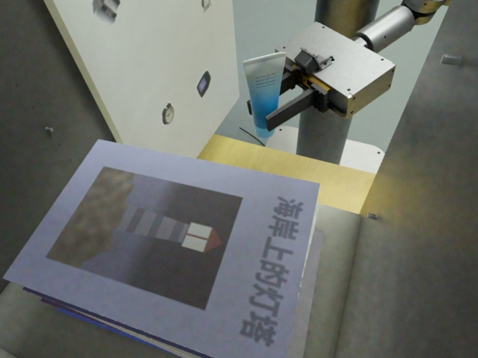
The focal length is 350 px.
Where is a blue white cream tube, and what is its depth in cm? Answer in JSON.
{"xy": [264, 82], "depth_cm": 43.7}
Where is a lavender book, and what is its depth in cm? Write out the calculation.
Pixel: (122, 220)
Opposite edges: (36, 228), (300, 281)
Size in the image = √((300 − 36)² + (281 − 228)²) = 269 px
Real size ≈ 25.0 cm
Distance from the camera = focal length × real size ÷ size in the image = 350 × 25.0 ÷ 269 = 32.5 cm
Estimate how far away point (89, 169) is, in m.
0.374
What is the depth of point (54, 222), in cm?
33.8
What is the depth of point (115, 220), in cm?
33.1
